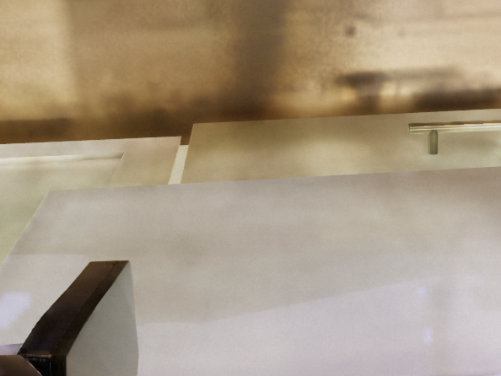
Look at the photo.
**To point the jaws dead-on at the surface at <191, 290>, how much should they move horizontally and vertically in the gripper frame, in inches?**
left by 2.0 in, down by 1.4 in

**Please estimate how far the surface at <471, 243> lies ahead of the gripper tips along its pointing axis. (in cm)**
10.6 cm

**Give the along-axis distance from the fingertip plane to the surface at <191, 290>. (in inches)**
2.9 in

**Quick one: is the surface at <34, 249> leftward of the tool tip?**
yes

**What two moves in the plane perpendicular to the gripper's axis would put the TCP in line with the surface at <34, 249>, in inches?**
left by 4.3 in, down by 1.4 in

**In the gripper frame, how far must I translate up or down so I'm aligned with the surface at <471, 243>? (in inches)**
down by 1.3 in

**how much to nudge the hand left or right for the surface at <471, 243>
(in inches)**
right by 1.5 in

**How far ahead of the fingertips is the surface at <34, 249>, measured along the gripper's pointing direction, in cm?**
10.6 cm

